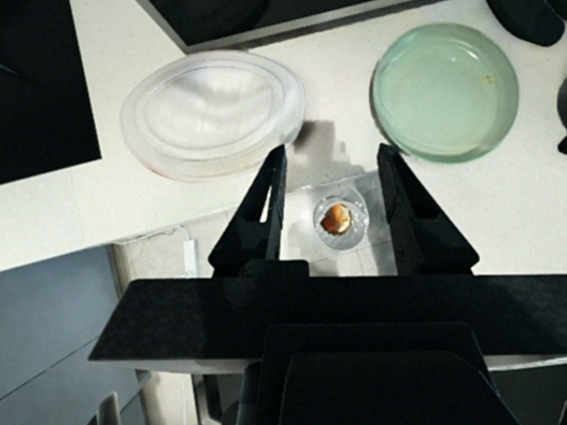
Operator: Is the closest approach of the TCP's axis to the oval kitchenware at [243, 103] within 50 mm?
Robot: no
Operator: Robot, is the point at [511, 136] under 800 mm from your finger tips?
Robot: yes
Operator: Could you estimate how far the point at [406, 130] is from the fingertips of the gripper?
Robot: ~244 mm
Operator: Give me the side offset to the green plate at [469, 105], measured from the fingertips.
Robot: 220 mm to the right
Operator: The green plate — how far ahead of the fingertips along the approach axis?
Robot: ~209 mm
